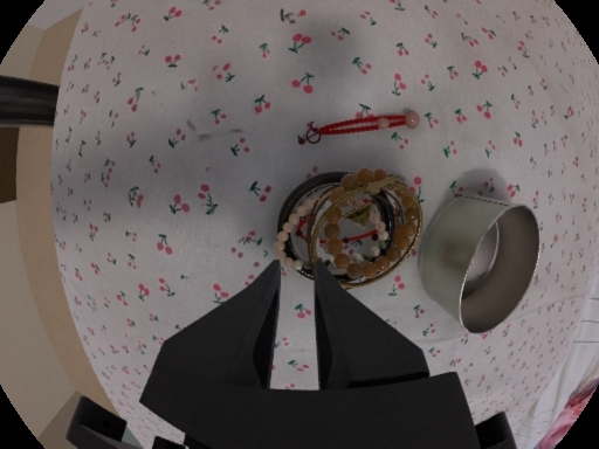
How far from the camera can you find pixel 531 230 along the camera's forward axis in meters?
0.120

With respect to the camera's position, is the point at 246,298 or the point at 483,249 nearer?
the point at 246,298

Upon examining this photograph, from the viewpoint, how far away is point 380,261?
145mm

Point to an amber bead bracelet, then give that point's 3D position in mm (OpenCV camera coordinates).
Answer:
[355, 268], at (34, 27, 141)

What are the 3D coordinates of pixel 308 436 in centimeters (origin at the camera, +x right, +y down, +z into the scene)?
(0.2, 3.9, 3.0)

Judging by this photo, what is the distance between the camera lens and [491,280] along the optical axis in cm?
16.4

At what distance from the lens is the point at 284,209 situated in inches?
5.71

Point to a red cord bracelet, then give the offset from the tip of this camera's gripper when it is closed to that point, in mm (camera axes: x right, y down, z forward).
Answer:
(408,119), offset (73, -92, 14)

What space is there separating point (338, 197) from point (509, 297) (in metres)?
0.178

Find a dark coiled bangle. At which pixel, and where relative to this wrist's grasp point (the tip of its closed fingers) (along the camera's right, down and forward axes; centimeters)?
(335, 178), offset (2.2, -5.1, 1.9)

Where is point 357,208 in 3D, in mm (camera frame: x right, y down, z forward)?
(31, -9, 124)

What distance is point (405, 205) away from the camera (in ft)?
0.479

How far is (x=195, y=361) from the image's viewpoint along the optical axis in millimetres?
40

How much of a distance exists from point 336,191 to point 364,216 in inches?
0.83

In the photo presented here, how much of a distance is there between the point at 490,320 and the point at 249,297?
19.2cm

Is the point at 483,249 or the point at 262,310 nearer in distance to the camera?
the point at 262,310

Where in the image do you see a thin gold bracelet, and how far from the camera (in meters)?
(356, 214), 0.125 meters

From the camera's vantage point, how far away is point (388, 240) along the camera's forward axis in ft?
0.492

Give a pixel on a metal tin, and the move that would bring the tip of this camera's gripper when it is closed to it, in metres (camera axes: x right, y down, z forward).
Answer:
(466,269), offset (0.098, 0.003, -0.007)

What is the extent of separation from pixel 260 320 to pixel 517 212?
0.641 ft

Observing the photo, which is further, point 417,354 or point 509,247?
point 509,247

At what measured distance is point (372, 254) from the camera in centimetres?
14.8
